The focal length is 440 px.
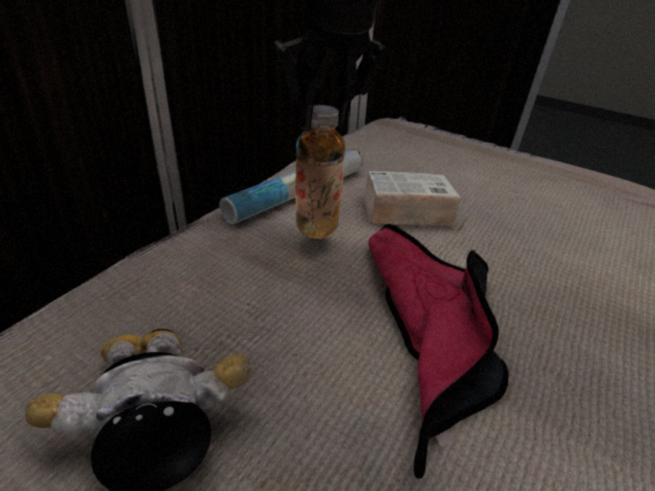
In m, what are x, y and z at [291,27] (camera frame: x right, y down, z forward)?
(-0.081, -0.487, 0.993)

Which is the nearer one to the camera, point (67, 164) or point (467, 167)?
point (67, 164)

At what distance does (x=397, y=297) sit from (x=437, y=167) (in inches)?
18.88

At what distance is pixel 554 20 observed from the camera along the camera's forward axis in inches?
47.35

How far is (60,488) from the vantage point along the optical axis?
354 mm

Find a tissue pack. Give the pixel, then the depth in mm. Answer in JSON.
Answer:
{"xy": [409, 204], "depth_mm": 704}

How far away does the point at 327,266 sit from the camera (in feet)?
2.037

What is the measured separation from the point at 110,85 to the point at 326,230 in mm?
546

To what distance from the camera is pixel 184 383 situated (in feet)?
1.223

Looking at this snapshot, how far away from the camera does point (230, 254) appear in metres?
0.624

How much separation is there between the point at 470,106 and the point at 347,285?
908mm

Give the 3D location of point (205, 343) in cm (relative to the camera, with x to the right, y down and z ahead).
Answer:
(-13.4, 10.7, 48.9)

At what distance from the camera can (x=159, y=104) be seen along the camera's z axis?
0.951 m

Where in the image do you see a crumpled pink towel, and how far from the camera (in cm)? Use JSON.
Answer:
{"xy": [427, 304], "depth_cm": 52.4}

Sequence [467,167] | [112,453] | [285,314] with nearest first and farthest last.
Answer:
[112,453]
[285,314]
[467,167]

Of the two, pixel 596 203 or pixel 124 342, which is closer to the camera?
pixel 124 342

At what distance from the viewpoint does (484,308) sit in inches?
19.46

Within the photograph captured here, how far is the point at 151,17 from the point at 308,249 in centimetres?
58.7

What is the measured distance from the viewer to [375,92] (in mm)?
1157
